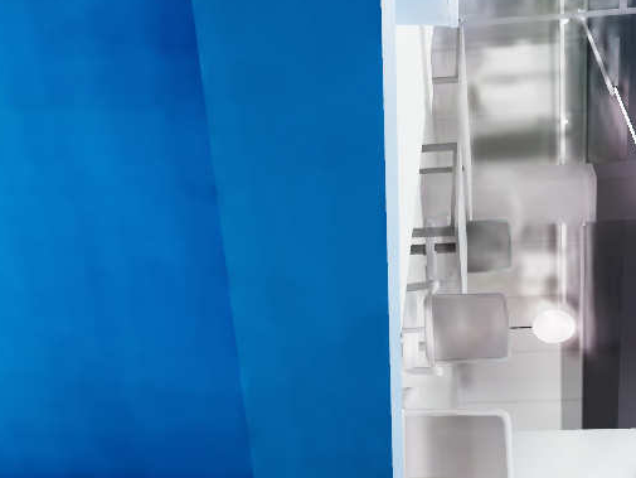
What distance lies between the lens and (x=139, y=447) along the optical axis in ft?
0.75

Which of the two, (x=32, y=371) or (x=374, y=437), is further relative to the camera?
(x=32, y=371)

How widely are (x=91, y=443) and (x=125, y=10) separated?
11.1 centimetres

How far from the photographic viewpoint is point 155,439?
22.8 cm

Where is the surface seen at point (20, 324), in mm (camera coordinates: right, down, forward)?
(-68, 20, 215)

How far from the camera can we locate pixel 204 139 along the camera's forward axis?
0.19 meters

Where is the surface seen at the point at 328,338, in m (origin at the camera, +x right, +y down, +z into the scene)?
(0.000, 0.004, 0.035)

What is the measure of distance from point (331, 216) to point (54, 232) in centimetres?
17.8

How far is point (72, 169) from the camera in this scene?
0.635ft

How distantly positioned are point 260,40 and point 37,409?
214 mm

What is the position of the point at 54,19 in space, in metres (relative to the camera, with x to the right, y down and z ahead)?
(-0.050, -0.042, 0.178)

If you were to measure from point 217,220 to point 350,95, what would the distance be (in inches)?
6.56

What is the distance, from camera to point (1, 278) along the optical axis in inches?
8.23

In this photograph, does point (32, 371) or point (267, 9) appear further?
point (32, 371)

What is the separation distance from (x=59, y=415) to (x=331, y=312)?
8.15 inches

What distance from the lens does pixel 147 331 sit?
8.34 inches

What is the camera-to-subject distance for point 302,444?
3.8cm

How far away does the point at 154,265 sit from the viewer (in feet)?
0.67

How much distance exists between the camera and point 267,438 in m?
0.04

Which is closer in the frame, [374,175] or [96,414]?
[374,175]
